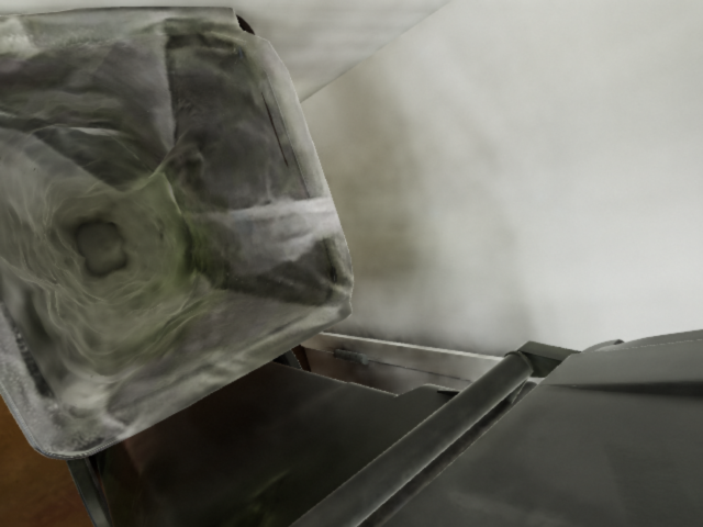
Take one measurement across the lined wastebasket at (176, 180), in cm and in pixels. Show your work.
Physical size: about 40.2 cm
Opposite edges: (176, 6), (176, 412)
Size in the image = 412 - 6 = 406 px
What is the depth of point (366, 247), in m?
0.962
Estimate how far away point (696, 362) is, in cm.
30.7
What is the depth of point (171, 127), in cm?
54.3
